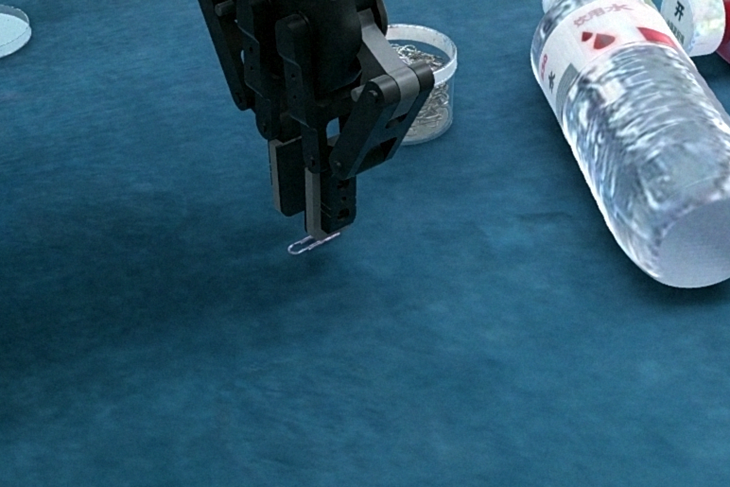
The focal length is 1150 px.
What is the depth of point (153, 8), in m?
0.713
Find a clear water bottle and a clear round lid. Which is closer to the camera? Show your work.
Clear water bottle: at (690, 225), depth ≈ 46.8 cm
Clear round lid: at (0, 24), depth ≈ 69.4 cm
Depths: 46.8 < 69.4
Closer to the camera: clear water bottle
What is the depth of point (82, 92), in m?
0.636
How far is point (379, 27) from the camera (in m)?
0.428
